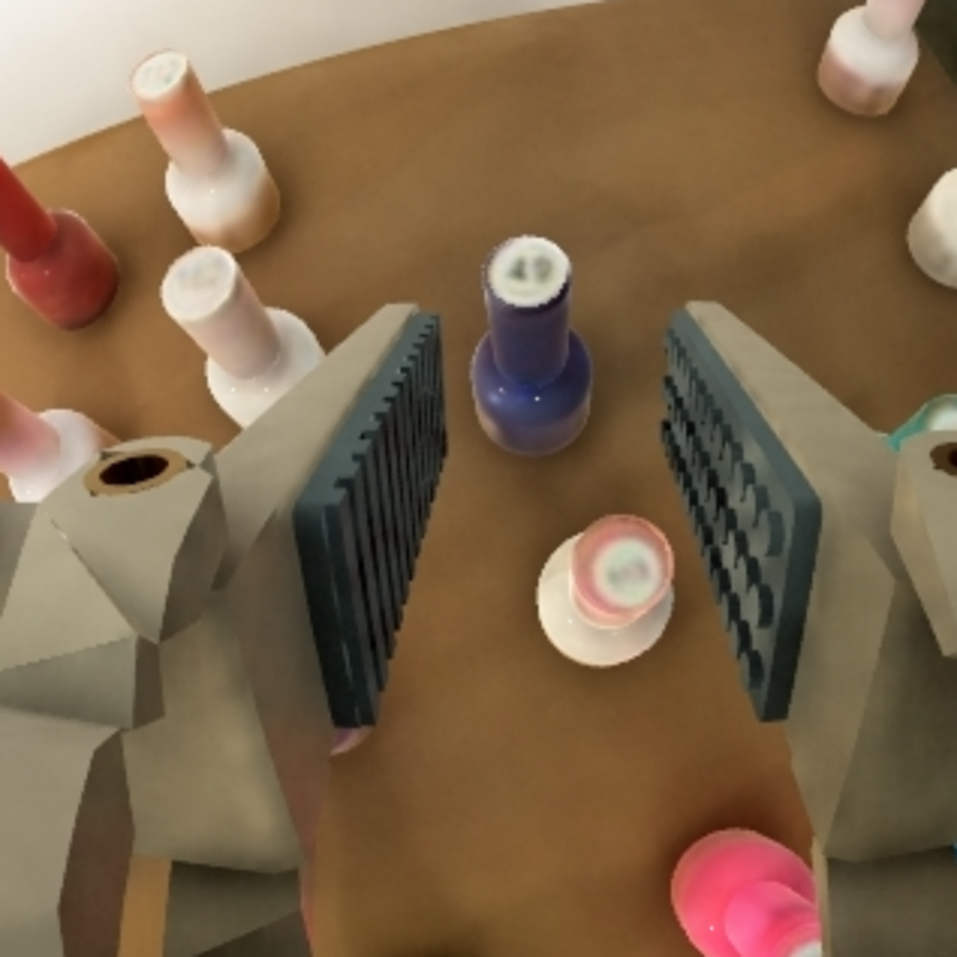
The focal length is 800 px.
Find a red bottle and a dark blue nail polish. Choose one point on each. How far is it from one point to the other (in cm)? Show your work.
Red bottle: at (79, 281), depth ≈ 19.6 cm
Dark blue nail polish: at (567, 413), depth ≈ 18.6 cm
Offset across the image ≈ 14.7 cm
Depth offset = 19.6 − 18.6 = 1.0 cm
Distance = √(offset across the image² + depth offset²) = √(14.7² + 1.0²) = 14.7 cm
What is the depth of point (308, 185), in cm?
23.3
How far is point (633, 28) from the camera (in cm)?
26.1
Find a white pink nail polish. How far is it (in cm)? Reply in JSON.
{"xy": [871, 61], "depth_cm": 22.8}
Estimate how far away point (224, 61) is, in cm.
24.2
